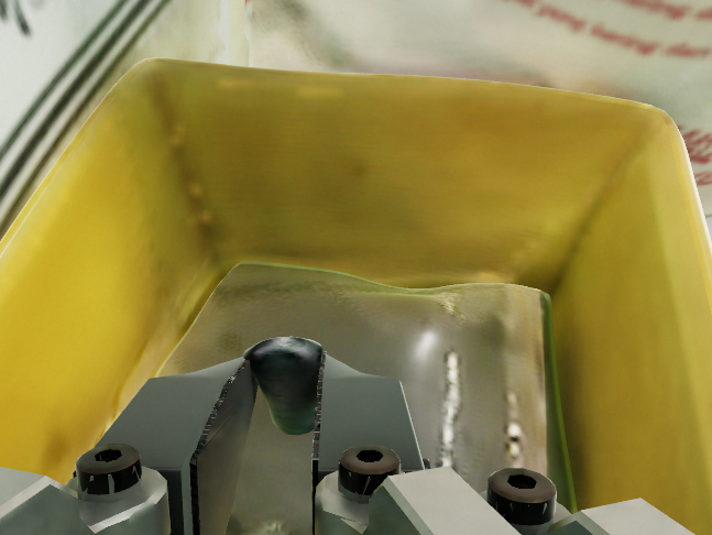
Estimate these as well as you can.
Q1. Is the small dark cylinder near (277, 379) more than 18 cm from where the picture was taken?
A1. No.

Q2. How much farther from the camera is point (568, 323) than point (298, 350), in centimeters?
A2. 9.0

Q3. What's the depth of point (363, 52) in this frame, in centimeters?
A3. 19.4

